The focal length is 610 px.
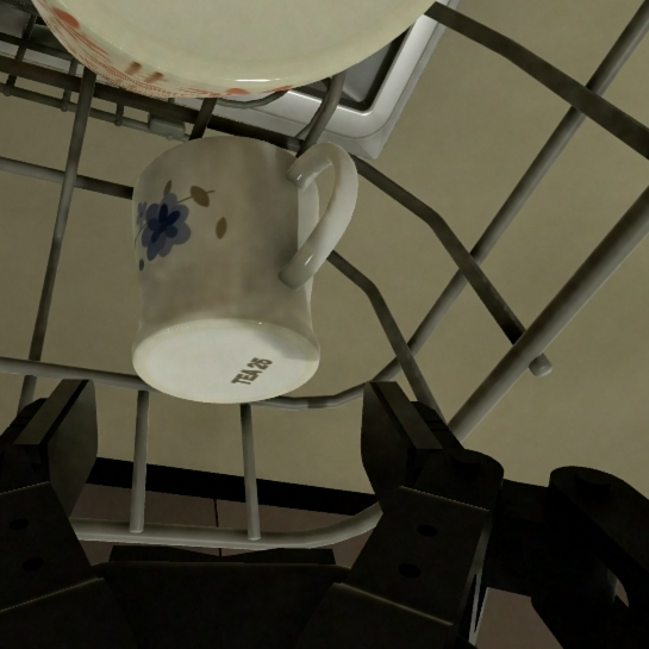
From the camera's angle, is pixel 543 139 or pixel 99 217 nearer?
pixel 99 217

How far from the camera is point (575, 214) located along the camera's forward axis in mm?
937

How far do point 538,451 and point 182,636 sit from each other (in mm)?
1359

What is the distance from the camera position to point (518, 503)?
0.110 meters

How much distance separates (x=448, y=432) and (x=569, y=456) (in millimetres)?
1345

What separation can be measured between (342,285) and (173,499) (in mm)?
483

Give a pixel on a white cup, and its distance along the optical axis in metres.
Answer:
[251,237], 0.170 metres

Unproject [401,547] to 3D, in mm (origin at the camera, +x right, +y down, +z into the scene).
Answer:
(9, 27, 78)

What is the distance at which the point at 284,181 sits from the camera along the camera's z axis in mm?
183

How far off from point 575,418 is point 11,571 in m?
1.324

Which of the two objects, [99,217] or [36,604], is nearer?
[36,604]

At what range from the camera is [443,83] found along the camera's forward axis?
754mm

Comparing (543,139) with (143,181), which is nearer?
(143,181)

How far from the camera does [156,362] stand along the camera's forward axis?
17.2cm

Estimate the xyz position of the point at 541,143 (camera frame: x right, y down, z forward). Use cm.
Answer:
(26.9, -23.3, 84.3)

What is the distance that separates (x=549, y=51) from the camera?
2.498ft

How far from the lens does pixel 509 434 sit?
1.272 metres

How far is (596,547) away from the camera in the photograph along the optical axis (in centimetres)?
9.7
